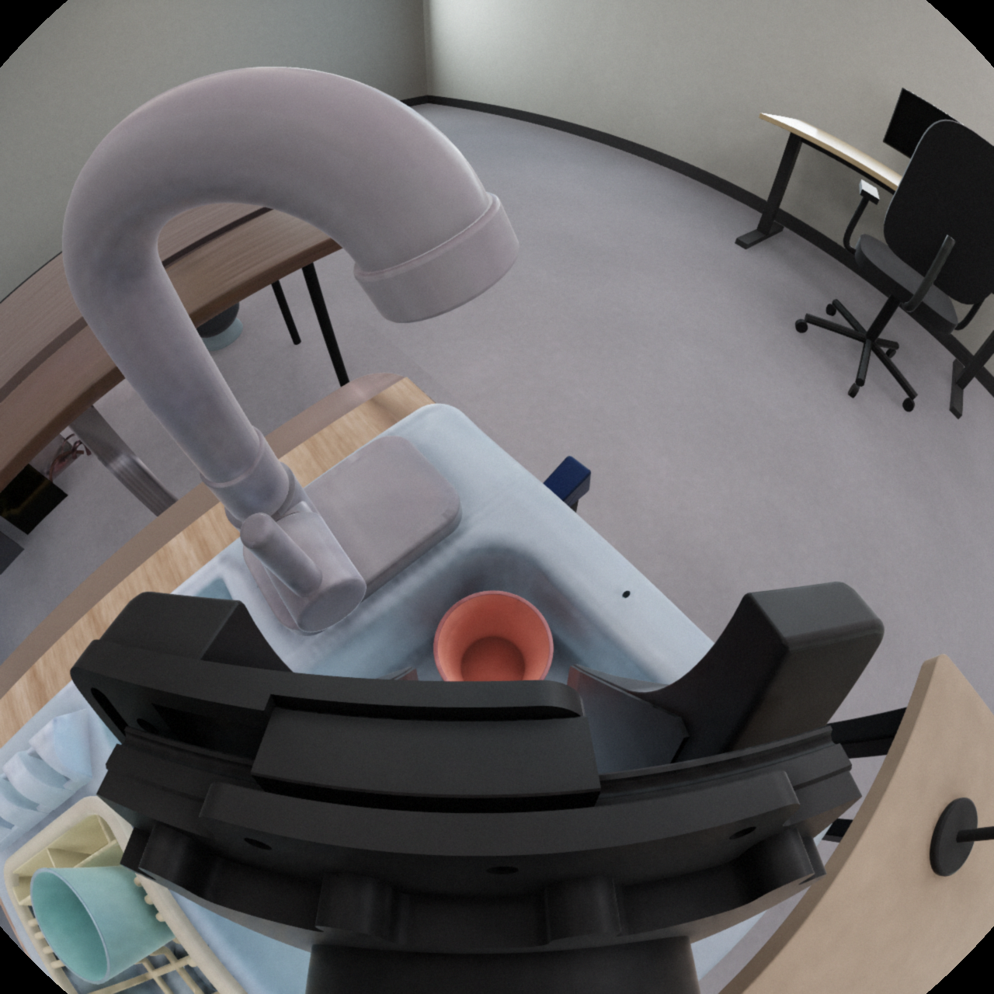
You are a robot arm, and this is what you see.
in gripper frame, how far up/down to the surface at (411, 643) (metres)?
0.022 metres down
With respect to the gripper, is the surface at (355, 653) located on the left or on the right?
left
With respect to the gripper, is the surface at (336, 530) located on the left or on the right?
left
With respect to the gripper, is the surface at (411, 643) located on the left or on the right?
left
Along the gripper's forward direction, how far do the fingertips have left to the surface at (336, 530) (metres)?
0.039 metres
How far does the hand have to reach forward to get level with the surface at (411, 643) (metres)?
0.038 metres
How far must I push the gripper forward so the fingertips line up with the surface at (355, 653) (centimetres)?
1.6 centimetres
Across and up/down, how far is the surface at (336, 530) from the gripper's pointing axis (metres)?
0.060 metres to the left and 0.038 metres up
